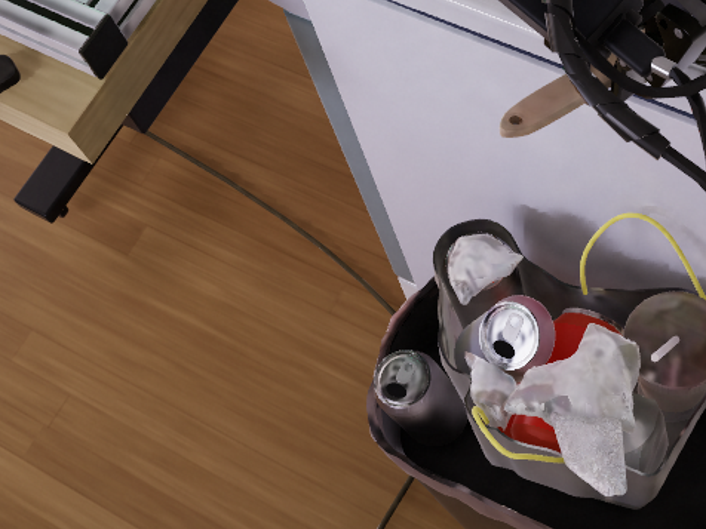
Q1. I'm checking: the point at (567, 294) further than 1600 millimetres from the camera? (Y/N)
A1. N

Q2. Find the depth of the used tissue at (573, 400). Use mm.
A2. roughly 893 millimetres

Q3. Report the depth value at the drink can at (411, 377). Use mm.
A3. roughly 1094 millimetres

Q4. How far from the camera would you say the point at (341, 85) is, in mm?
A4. roughly 1046 millimetres

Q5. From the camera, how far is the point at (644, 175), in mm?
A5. roughly 886 millimetres

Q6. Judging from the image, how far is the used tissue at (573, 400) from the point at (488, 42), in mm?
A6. roughly 274 millimetres

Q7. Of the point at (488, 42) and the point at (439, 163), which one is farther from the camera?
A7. the point at (439, 163)

